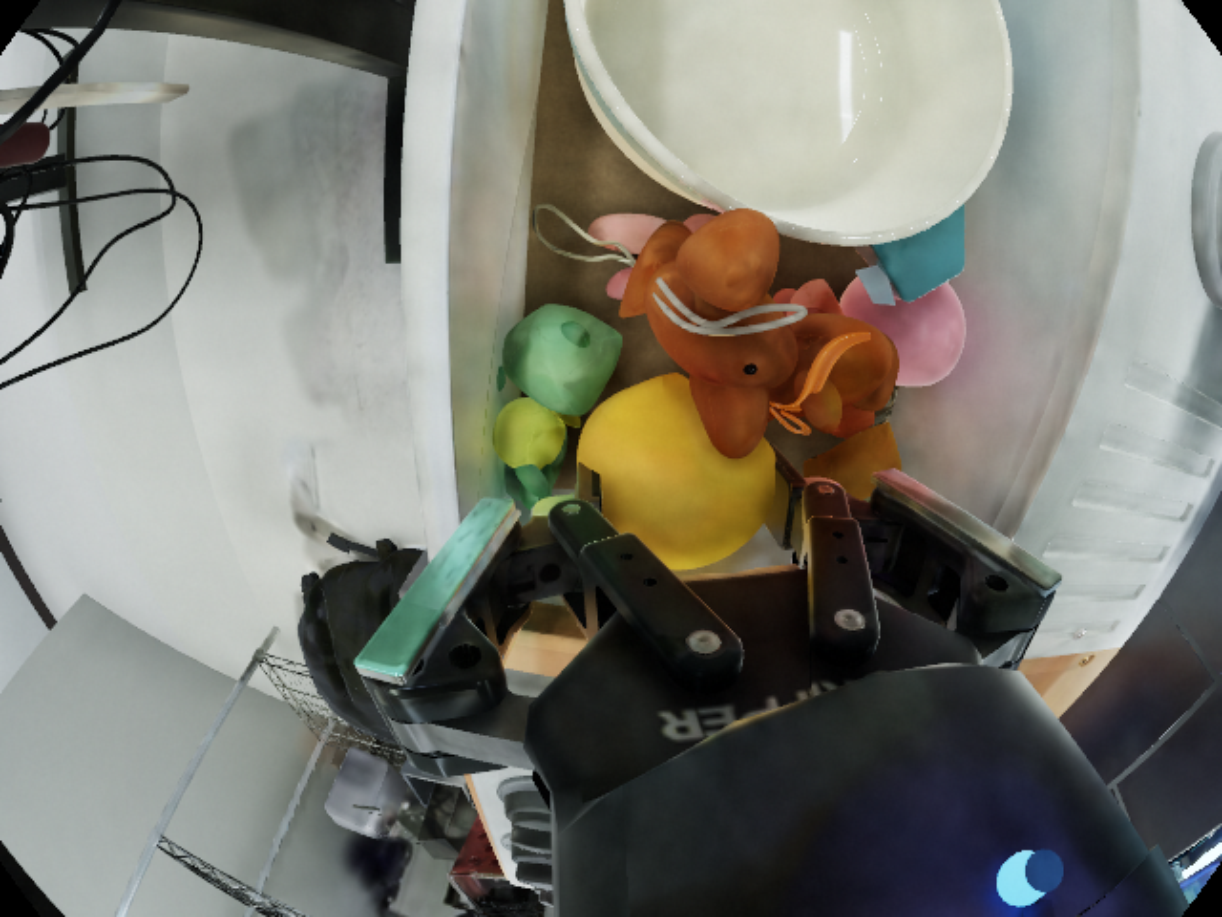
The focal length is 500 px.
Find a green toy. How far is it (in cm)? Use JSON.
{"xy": [558, 365], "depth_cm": 14.2}
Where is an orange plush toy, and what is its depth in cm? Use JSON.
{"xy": [720, 356], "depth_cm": 11.2}
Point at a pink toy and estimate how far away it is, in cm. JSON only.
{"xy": [632, 237], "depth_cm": 14.9}
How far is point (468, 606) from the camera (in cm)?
9.2
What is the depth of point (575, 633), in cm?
13.6
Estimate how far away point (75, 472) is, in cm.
99.1
